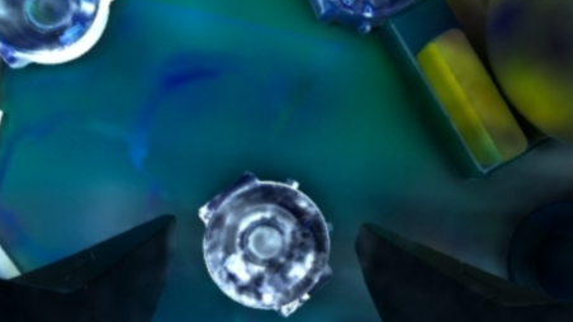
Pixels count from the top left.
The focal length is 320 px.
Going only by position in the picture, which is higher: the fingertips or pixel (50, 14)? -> pixel (50, 14)
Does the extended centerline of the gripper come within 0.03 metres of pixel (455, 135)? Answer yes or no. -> no
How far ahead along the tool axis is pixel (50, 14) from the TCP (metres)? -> 0.042
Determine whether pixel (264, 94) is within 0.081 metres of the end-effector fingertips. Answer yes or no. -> yes
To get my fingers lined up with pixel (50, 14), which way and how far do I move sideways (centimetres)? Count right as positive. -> -8.1
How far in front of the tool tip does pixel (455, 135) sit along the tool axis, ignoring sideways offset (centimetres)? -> 1.8
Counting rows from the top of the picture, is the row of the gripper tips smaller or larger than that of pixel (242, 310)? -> smaller
